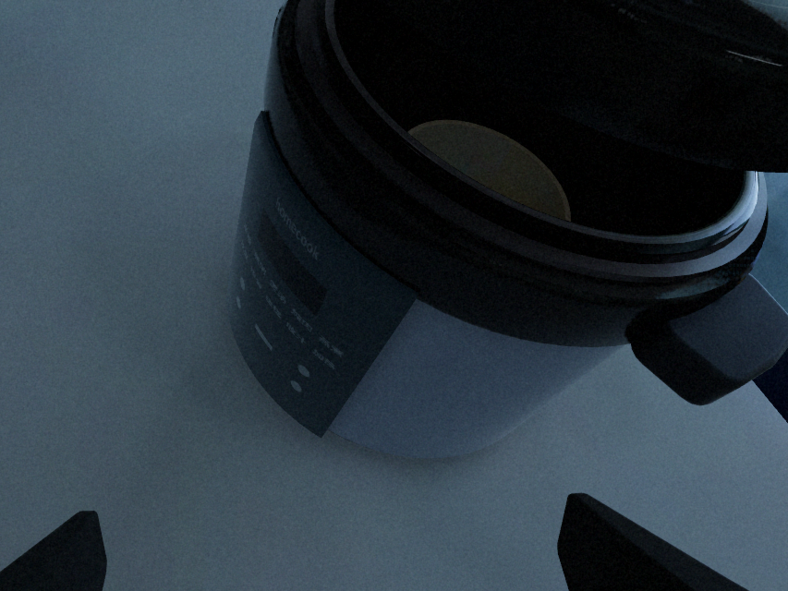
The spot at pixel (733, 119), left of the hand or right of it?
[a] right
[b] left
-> [a] right
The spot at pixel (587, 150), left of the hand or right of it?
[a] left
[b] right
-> [b] right
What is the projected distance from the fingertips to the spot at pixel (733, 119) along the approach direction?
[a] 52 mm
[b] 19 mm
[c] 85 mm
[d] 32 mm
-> [c] 85 mm
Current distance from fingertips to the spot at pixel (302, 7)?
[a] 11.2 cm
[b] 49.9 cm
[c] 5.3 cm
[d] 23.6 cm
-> [d] 23.6 cm
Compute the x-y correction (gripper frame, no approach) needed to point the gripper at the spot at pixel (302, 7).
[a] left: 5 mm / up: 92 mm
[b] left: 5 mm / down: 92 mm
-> [a] left: 5 mm / up: 92 mm
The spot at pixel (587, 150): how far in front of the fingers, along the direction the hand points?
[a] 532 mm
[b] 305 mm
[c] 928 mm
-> [b] 305 mm
